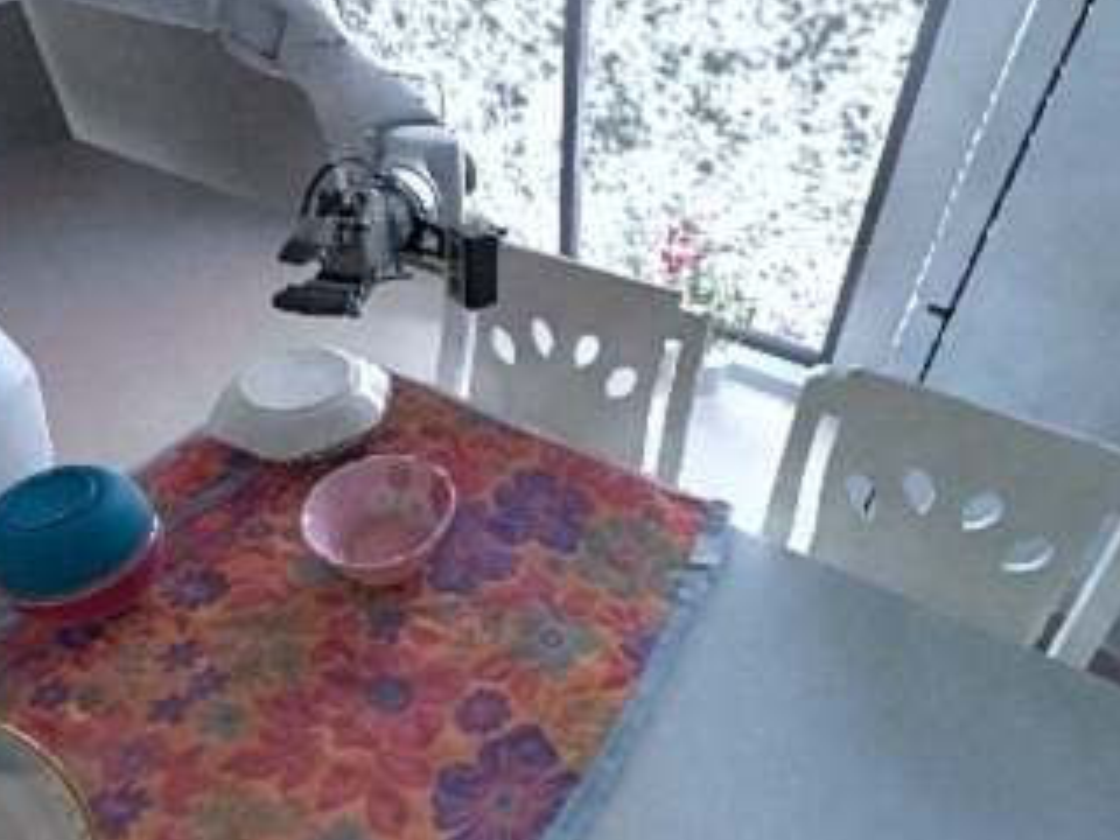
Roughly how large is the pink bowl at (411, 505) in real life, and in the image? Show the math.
Physical size: about 13.1 cm
Edge pixels: (322, 480), (436, 545)
Apparent size = sqrt((436 - 322)^2 + (545 - 480)^2) = 131 px
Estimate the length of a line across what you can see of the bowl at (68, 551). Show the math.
Physical size: about 11.2 cm
Edge pixels: (34, 476), (91, 591)
Apparent size = sqrt((91 - 34)^2 + (591 - 476)^2) = 128 px
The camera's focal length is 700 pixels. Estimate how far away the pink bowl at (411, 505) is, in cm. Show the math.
Depth = focal length * physical size / apparent size = 700 * 13.1 / 131 = 70.0 cm
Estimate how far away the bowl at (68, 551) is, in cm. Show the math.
Depth = focal length * physical size / apparent size = 700 * 11.2 / 128 = 61.2 cm
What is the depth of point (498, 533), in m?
0.740
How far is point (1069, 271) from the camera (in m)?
1.043
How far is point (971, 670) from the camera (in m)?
0.669
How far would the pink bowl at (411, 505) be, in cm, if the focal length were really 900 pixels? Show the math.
Depth = focal length * physical size / apparent size = 900 * 13.1 / 131 = 90.0 cm
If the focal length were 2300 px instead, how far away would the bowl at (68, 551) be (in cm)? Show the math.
Depth = focal length * physical size / apparent size = 2300 * 11.2 / 128 = 201.2 cm
